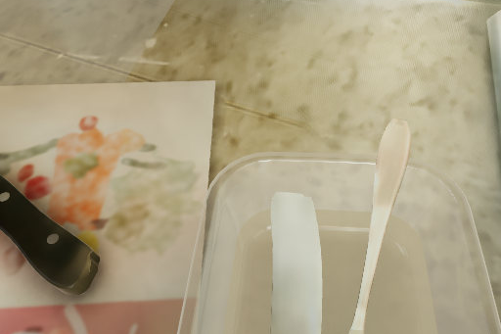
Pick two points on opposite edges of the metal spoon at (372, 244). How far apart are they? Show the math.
Real span ≈ 9.0 cm
Endpoints: (354, 329), (401, 118)
Apparent span = √((401 − 354)² + (329 − 118)²) = 216 px
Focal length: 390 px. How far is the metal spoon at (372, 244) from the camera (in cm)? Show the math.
Depth = focal length × real span / apparent span = 390 × 9.0 / 216 = 16.2 cm
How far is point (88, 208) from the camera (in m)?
0.214
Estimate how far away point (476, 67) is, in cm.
28.2
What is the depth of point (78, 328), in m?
0.179
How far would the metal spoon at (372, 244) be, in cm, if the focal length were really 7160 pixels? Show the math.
Depth = focal length × real span / apparent span = 7160 × 9.0 / 216 = 298.3 cm
